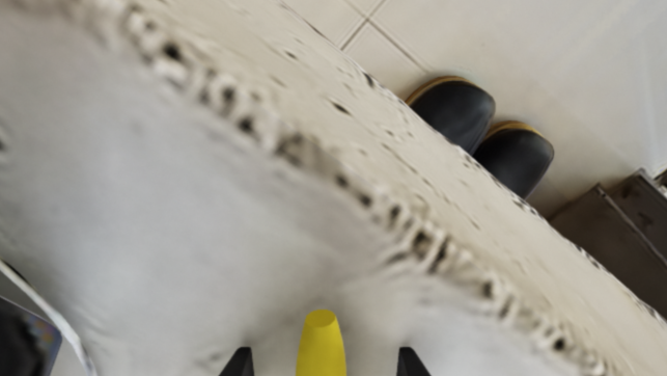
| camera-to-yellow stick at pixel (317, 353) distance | 10.9 centimeters |
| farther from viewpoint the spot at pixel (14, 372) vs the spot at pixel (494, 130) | the spot at pixel (494, 130) |
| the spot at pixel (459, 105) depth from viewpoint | 61.7 centimeters |
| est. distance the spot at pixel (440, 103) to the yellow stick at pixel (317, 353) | 54.5 centimeters |
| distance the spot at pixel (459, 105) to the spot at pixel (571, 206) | 28.3 centimeters |
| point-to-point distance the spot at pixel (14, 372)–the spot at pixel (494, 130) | 64.9 centimeters |
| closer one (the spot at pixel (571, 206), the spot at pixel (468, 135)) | the spot at pixel (468, 135) |
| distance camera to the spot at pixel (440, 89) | 61.9 centimeters |
